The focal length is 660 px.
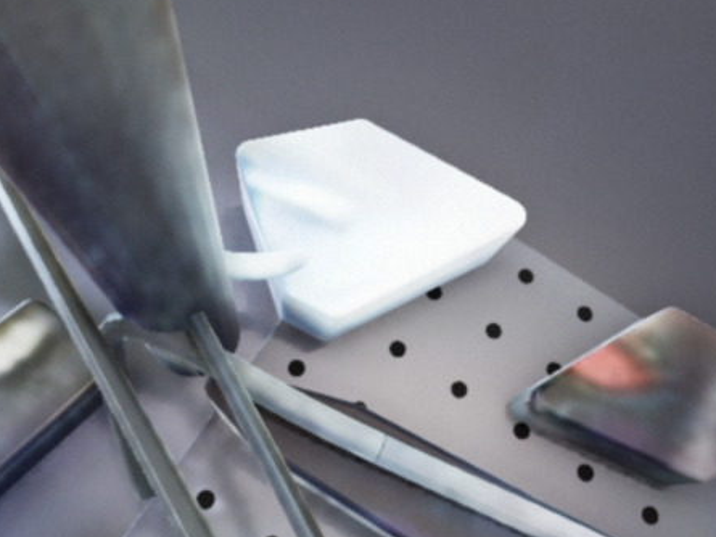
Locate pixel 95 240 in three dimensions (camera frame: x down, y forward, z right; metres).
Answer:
(-0.005, 0.110, -0.044)

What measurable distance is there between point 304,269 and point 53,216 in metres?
0.096

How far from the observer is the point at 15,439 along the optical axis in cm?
19.0

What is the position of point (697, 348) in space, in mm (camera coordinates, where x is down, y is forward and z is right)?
(27, 220, 113)

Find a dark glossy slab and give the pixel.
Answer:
(684, 380)

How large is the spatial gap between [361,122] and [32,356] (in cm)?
12.5

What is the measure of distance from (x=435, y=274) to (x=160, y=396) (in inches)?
4.07

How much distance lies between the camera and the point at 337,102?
27.3 centimetres

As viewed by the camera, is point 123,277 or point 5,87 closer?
point 5,87

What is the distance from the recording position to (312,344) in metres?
0.227

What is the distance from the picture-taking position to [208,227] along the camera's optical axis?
0.134 m

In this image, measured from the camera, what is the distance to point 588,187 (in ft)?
0.900

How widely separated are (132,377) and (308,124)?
0.392 feet

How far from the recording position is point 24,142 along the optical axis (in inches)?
3.17

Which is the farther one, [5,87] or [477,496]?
[477,496]

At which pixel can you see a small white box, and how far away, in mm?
(374,235), 201 mm

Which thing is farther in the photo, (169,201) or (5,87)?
(169,201)

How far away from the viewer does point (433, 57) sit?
28.7cm

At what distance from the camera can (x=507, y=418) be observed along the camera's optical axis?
0.227m
